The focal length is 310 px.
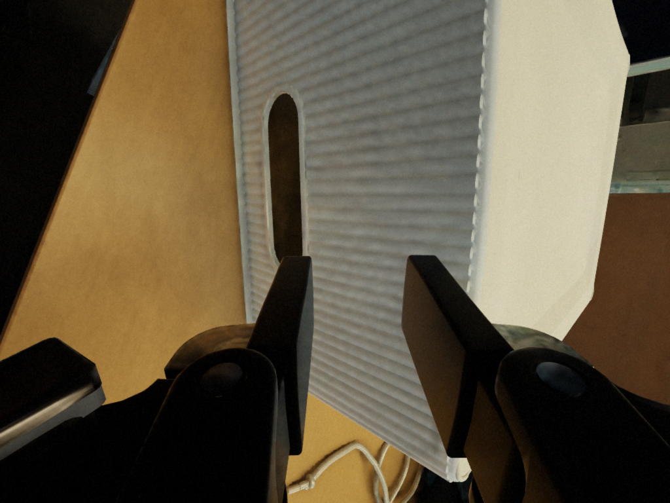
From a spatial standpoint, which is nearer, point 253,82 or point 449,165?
point 449,165

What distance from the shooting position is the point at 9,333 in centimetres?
14.7

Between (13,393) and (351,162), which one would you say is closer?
(13,393)

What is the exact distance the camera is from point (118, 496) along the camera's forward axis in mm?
24

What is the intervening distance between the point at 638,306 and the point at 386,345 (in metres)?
0.662

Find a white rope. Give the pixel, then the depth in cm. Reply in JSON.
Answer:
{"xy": [312, 477], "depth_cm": 29.5}

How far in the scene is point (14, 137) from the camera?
0.640 meters

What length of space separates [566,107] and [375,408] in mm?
229

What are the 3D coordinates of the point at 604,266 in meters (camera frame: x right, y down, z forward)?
(0.509, 0.029, 0.590)

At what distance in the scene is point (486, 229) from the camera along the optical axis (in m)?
0.113

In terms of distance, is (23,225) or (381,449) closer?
(381,449)

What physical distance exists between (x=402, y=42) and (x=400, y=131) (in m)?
0.032

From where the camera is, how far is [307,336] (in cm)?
6.4

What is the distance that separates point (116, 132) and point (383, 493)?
0.437 m

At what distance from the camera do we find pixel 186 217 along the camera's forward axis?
19.5 centimetres

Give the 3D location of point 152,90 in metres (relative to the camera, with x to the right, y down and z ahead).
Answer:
(-0.102, -0.090, 0.173)

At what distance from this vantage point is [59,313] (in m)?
0.159

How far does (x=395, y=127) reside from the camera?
0.418 feet
